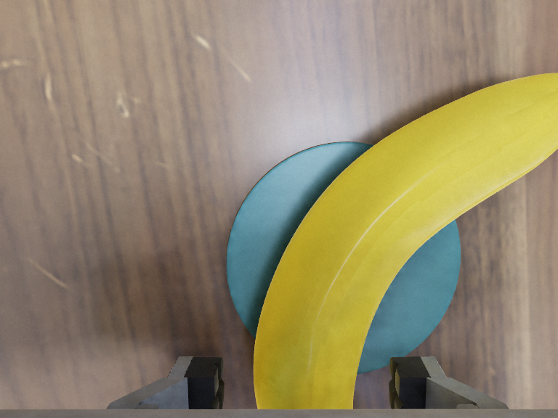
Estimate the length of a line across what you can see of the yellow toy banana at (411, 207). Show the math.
Physical size: about 13.1 cm
Opposite edges: (256, 402), (515, 79)
Size in pixels = sqrt((515 - 256)^2 + (402 - 79)^2) = 414 px
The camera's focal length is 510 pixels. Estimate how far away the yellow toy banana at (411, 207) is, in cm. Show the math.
Depth = focal length * physical size / size in pixels = 510 * 13.1 / 414 = 16.1 cm
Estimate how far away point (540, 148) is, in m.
0.15
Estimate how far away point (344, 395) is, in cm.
15.9
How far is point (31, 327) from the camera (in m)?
0.18
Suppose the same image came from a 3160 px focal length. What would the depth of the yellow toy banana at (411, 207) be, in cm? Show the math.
Depth = focal length * physical size / size in pixels = 3160 * 13.1 / 414 = 100.0 cm
